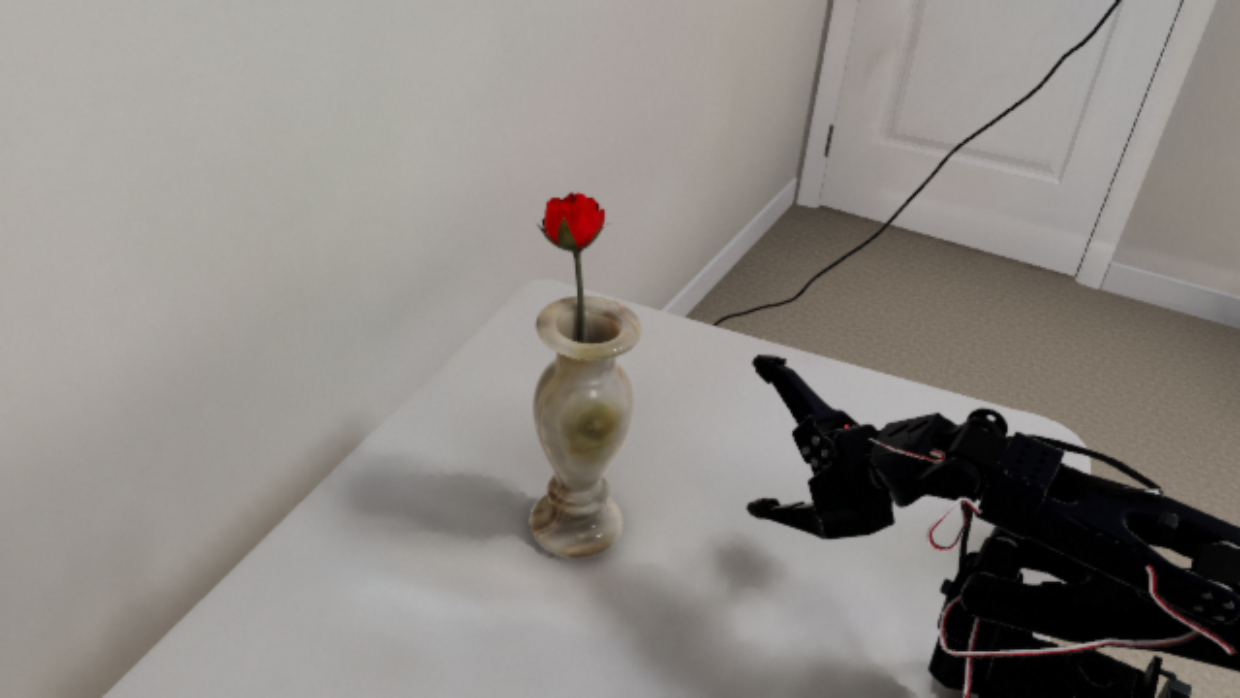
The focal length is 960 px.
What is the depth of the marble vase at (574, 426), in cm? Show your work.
Real size ≈ 6.8 cm
Edge pixels: (535, 425), (629, 428)
Size in the image = √((629 - 535)² + (428 - 425)²) = 94 px
Distance from the camera = focal length × real size / size in the image = 960 × 6.8 / 94 = 69.4 cm
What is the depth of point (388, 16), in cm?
115.2
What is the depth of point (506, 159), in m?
1.49
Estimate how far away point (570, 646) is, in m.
0.68
